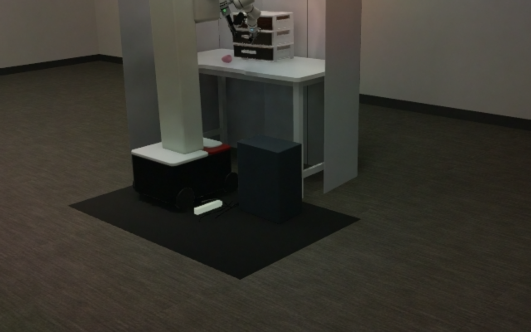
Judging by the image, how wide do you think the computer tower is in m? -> 0.36
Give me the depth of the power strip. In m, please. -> 3.87
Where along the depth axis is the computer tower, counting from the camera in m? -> 3.69
